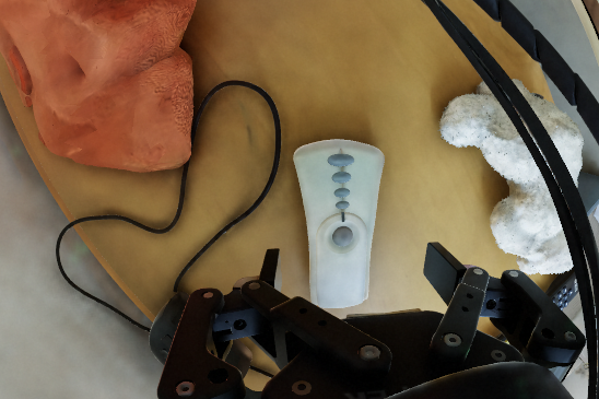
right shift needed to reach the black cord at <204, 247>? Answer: No.
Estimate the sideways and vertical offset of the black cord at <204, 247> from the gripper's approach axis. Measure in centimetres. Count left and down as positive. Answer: (+10.9, +2.1)
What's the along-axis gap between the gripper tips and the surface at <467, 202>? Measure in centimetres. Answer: 6.1
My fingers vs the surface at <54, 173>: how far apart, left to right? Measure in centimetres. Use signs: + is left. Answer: +27.1
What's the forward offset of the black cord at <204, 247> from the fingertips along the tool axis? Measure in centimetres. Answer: 5.3
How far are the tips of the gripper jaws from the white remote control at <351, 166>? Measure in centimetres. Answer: 5.6
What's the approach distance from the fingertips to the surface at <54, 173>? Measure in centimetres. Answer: 5.5
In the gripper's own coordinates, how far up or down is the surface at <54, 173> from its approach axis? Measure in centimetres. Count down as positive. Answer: -5.2
